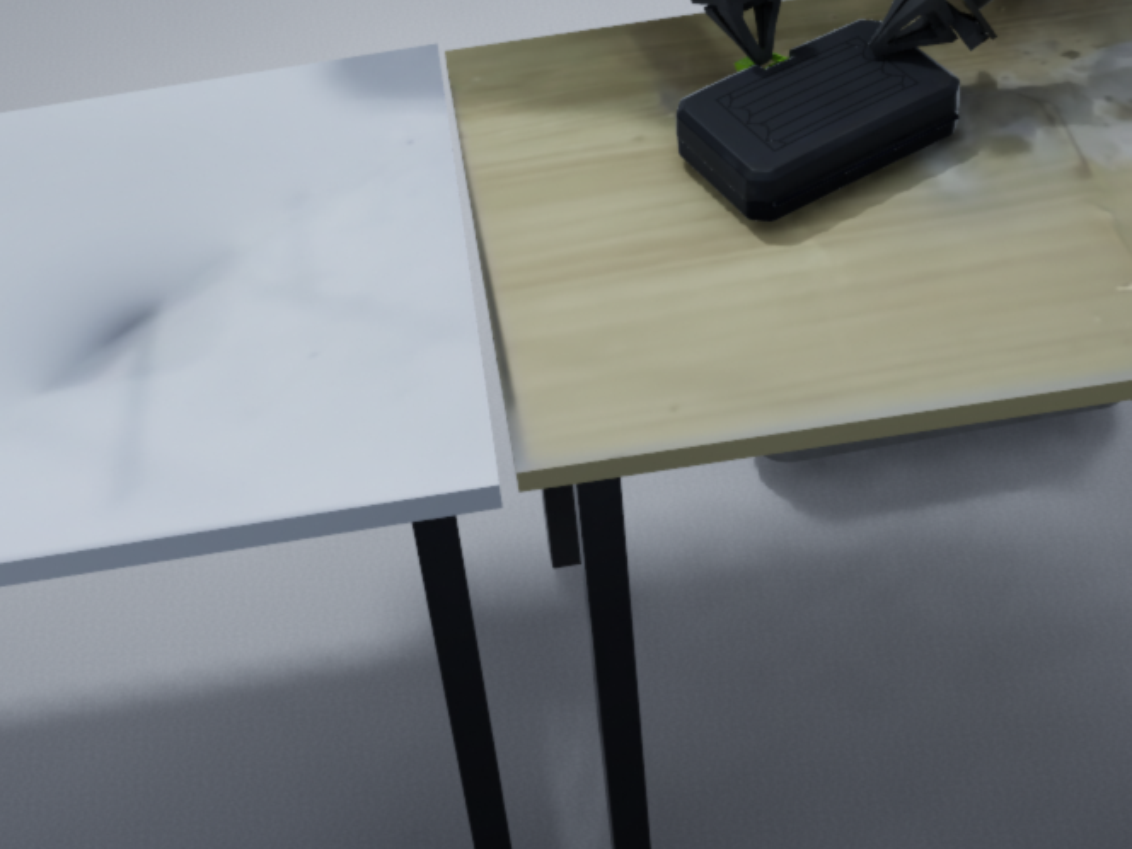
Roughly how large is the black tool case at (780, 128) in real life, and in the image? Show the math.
Actual size ≈ 25.4 cm
Edge pixels: (695, 170), (929, 56)
Size in pixels = sqrt((929 - 695)^2 + (170 - 56)^2) = 260 px
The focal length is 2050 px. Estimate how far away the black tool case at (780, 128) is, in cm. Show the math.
Distance = focal length * actual size / size in pixels = 2050 * 25.4 / 260 = 200.3 cm
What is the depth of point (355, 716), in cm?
246.3
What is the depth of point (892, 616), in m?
2.49
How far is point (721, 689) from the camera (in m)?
2.44
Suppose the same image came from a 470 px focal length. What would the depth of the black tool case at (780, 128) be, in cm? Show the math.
Distance = focal length * actual size / size in pixels = 470 * 25.4 / 260 = 45.9 cm
